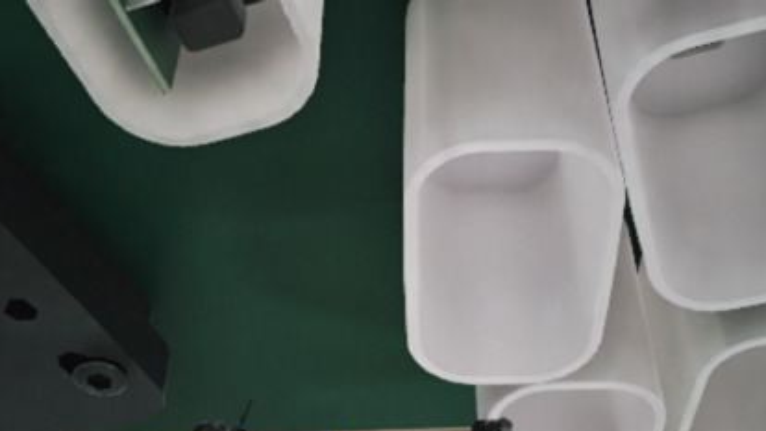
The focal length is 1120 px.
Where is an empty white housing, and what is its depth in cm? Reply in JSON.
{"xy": [544, 154], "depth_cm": 19.0}
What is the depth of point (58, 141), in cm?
19.2
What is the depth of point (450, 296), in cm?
17.9
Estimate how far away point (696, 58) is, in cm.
17.5
